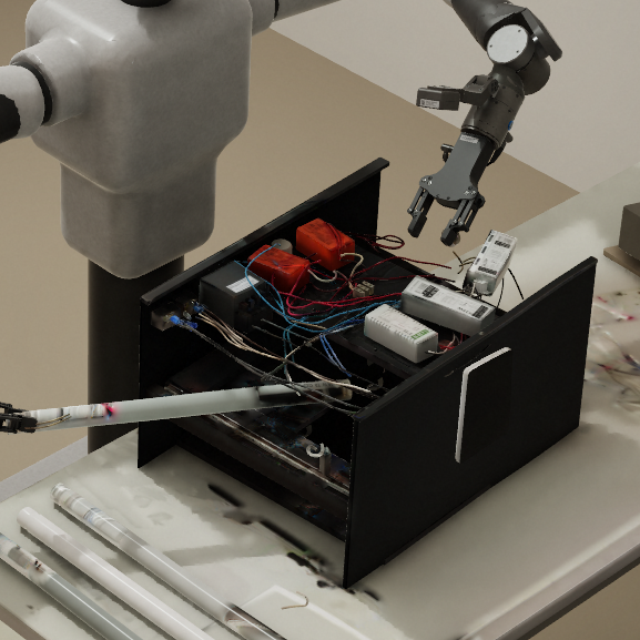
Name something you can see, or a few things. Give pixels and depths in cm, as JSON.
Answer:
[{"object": "fluorescent tube", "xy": [89, 515], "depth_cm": 345.8}, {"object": "orange driver", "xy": [306, 239], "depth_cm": 357.7}, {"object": "ballast", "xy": [424, 304], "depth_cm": 345.1}]

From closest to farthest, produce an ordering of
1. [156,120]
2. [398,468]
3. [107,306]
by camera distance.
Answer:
[398,468], [156,120], [107,306]

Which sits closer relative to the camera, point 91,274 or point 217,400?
point 217,400

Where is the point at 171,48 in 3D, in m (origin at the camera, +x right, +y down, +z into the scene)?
(-0.185, -0.339, 3.581)

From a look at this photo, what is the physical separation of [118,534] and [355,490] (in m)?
0.31

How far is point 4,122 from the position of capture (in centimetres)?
348.2

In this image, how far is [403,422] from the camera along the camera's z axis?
3331 mm

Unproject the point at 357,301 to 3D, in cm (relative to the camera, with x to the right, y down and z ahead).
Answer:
(4.6, -2.3, 352.3)

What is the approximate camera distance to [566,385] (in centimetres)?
361.1

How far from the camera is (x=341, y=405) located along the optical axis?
368.4 cm

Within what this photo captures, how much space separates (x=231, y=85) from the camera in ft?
12.12

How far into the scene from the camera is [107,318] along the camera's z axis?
3.86m

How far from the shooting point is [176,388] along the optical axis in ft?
11.52

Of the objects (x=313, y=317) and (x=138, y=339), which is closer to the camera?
(x=313, y=317)

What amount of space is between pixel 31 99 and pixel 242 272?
0.33 meters

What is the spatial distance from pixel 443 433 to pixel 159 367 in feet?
1.20

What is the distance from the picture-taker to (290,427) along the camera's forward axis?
347.1 centimetres

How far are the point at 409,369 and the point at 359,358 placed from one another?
19.4 centimetres
